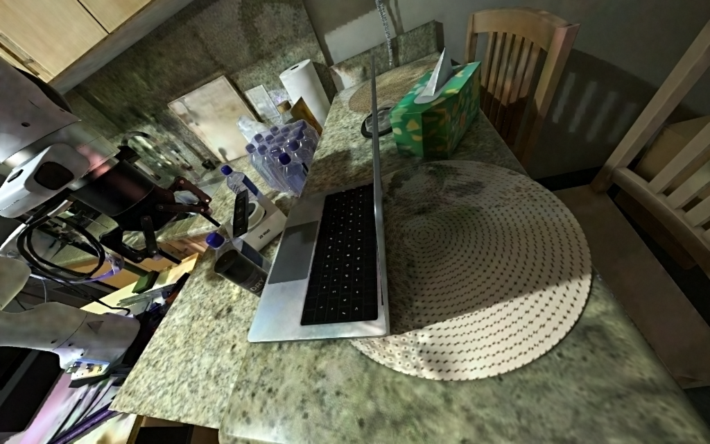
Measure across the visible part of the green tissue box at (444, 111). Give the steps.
Actual span ≈ 14.9 cm
Opposite edges: (411, 90), (468, 126)
Span in pixels = √((468 - 411)² + (126 - 90)²) = 67 px
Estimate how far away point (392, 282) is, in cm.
31.3
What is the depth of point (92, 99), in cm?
112.8
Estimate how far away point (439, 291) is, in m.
0.282
